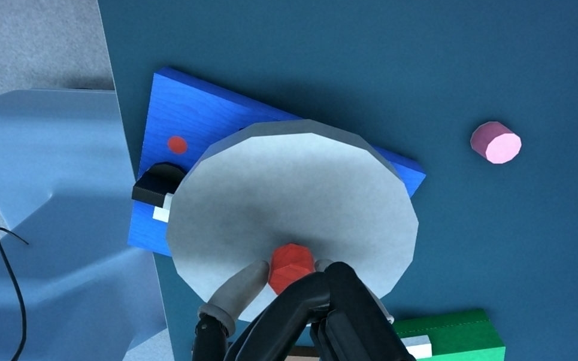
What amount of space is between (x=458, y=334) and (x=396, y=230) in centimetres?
22.5

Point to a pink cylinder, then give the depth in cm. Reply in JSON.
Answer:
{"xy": [504, 147], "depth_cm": 22.8}

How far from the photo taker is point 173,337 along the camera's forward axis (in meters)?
0.393

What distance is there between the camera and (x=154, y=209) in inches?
10.32

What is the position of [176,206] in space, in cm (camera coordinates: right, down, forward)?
(-6.7, 1.5, 18.6)

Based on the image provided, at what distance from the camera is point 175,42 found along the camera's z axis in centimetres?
21.8

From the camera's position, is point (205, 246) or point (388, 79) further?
point (388, 79)

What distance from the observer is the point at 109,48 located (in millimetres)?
224

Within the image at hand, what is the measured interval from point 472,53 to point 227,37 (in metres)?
0.169

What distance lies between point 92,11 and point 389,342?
109.1cm

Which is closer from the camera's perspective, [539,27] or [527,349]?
[539,27]

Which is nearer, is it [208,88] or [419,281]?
[208,88]

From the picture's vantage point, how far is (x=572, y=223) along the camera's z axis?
290 mm

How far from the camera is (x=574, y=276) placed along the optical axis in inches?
12.74

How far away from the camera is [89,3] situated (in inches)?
33.87

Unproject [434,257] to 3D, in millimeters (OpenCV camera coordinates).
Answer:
(146, 77, 314)

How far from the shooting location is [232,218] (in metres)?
0.190

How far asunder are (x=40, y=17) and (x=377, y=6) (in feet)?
3.486
